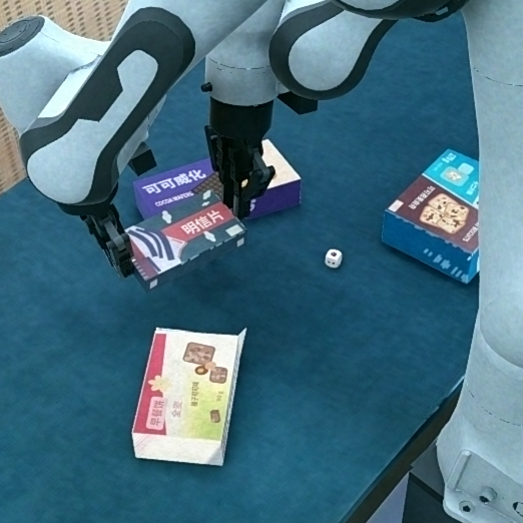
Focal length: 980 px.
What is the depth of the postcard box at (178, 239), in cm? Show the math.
Physical span ≈ 14.2 cm
Opposite edges: (133, 262), (232, 214)
Span in the image = √((232 − 133)² + (262 − 214)²) = 110 px
Distance from the camera = focal length × physical span / span in the image = 980 × 14.2 / 110 = 126.5 cm
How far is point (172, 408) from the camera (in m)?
1.114
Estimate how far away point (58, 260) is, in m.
1.365
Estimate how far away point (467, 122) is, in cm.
150.3
